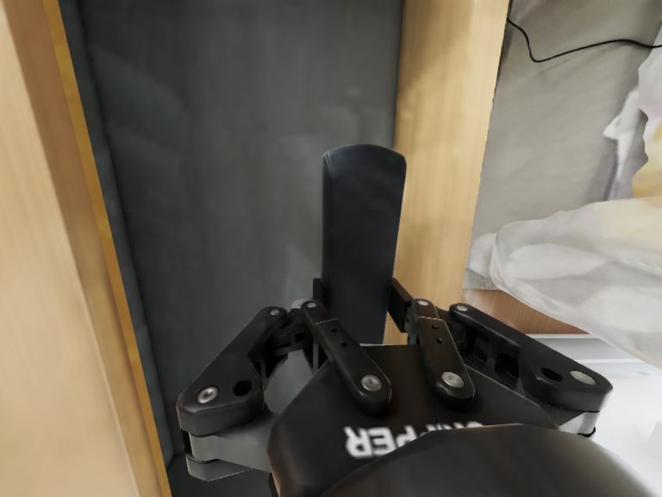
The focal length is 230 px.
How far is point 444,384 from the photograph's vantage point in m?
0.067

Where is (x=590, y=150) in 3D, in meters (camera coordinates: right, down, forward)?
(0.543, -0.205, 0.475)

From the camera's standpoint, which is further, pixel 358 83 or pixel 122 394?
pixel 358 83

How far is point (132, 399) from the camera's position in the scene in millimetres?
179

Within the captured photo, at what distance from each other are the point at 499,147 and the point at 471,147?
718 mm

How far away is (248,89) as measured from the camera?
0.298m

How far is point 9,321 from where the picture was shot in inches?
5.64

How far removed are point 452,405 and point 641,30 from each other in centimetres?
75.5

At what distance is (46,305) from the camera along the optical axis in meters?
0.142

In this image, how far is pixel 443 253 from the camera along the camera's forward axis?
0.204 m

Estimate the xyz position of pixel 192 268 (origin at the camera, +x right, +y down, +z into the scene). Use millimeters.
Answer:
(-215, 31, 352)

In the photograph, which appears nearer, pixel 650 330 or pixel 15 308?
pixel 15 308

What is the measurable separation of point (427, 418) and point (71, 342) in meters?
0.217

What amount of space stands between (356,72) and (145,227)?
369mm

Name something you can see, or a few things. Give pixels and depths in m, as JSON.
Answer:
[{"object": "black bar", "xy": [346, 229], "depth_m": 0.133}]

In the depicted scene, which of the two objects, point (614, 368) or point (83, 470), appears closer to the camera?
point (83, 470)

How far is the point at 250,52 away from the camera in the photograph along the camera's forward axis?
28.9 cm

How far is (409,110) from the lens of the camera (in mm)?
273
